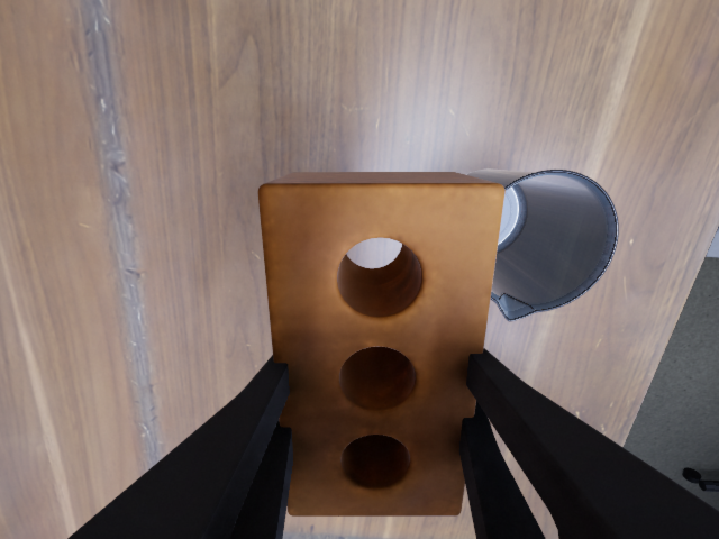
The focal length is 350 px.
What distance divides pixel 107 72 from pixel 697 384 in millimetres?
1960

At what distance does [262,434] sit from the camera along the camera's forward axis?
70 millimetres

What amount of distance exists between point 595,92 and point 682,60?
2.29 inches

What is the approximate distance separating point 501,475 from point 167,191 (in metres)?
0.275

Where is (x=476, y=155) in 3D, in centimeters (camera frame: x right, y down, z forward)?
(8.6, -8.4, 25.8)

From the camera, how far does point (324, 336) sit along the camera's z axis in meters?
0.087

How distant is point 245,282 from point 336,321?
220mm

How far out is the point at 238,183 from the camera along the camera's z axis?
10.32 inches

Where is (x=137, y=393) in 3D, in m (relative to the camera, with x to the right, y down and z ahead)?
(-0.206, 0.115, 0.321)

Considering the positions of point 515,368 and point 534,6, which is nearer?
point 534,6

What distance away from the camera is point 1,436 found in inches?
13.19

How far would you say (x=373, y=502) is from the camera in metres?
0.107

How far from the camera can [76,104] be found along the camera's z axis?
243 mm

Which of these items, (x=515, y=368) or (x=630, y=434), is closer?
(x=515, y=368)

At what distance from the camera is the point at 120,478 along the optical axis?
0.354 meters

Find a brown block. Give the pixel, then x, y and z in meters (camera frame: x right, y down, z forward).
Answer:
(406,408), at (0.013, 0.038, 0.095)

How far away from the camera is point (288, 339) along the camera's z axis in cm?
8.8

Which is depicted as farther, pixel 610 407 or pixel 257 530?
pixel 610 407
